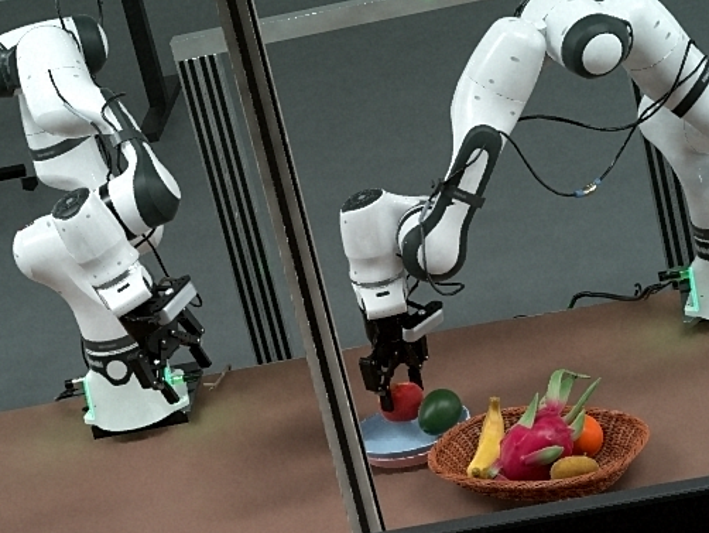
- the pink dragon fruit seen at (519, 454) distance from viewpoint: 3.86 m
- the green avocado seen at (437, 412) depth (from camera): 4.13 m
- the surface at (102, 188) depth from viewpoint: 3.98 m
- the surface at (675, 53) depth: 4.06 m
